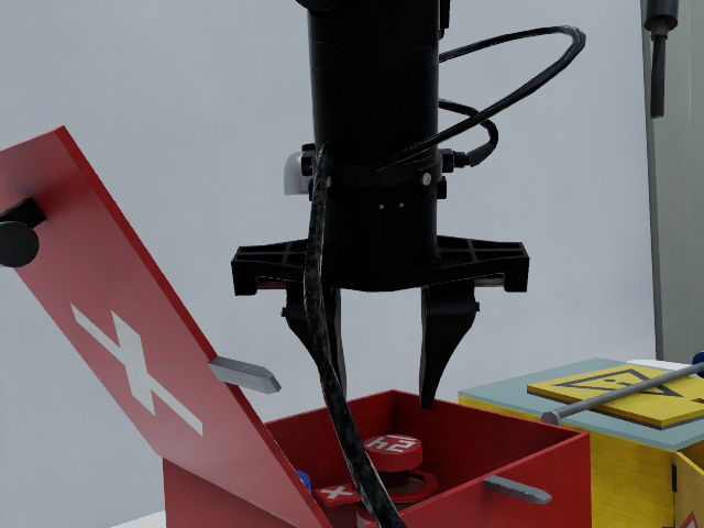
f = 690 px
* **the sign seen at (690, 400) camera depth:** 0.425 metres.
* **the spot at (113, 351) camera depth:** 0.263 metres.
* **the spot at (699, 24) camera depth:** 1.456 metres.
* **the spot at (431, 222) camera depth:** 0.321 metres.
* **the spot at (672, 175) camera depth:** 1.352 metres.
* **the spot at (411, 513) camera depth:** 0.252 metres.
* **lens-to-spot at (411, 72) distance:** 0.283 metres.
